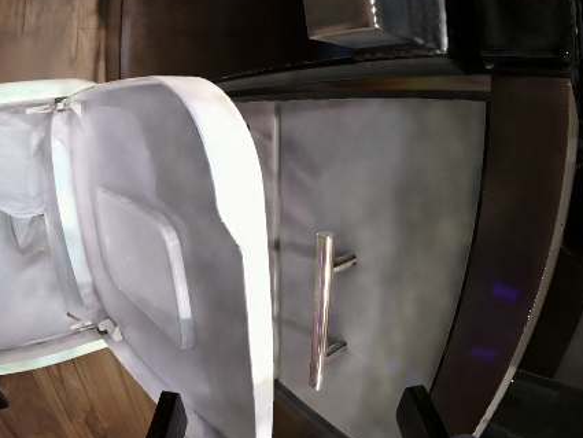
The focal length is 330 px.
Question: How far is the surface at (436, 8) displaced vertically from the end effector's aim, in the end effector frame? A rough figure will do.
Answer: 6in up

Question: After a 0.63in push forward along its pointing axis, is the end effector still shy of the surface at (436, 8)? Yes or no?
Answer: yes

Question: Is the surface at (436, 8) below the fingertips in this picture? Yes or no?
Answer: no

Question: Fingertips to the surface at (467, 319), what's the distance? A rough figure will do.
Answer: around 4in

